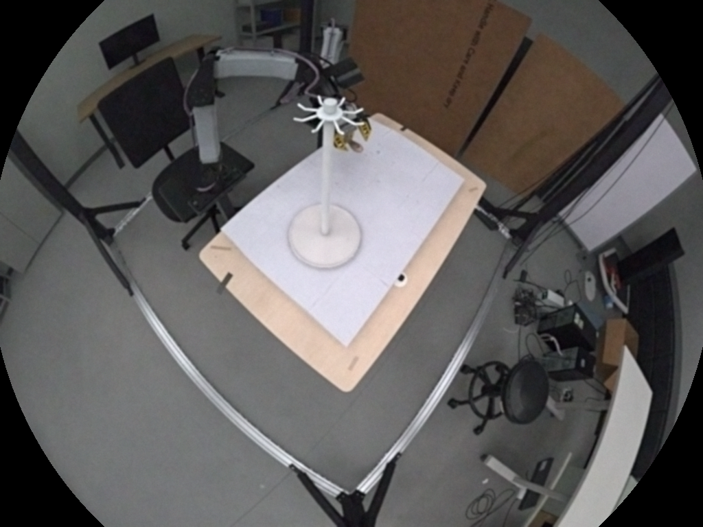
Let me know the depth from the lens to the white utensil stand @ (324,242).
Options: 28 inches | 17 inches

28 inches

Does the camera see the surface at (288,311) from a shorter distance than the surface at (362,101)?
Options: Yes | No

Yes

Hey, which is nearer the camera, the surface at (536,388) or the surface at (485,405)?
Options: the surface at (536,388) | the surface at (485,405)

the surface at (536,388)

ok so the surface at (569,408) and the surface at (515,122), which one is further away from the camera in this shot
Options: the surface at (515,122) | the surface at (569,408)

the surface at (515,122)

